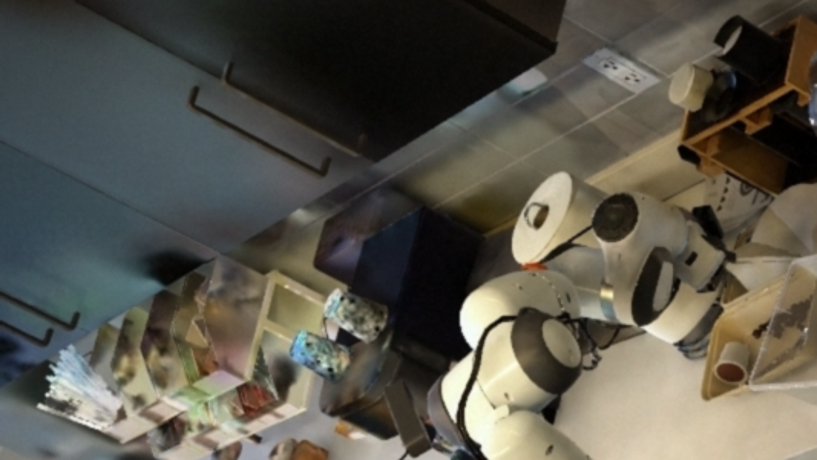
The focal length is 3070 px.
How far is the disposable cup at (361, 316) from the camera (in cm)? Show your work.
True span: about 9.6 cm
Edge pixels: (328, 300), (382, 327)
Span in pixels = sqrt((382 - 328)^2 + (327 - 300)^2) = 60 px
Depth = focal length * true span / span in pixels = 3070 * 9.6 / 60 = 491.2 cm
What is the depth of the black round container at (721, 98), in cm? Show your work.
True span: about 7.6 cm
Edge pixels: (710, 121), (734, 73)
Span in pixels = sqrt((734 - 710)^2 + (121 - 73)^2) = 54 px
Depth = focal length * true span / span in pixels = 3070 * 7.6 / 54 = 432.1 cm
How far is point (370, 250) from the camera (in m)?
4.94
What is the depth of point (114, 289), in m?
4.87
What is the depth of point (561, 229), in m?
4.39
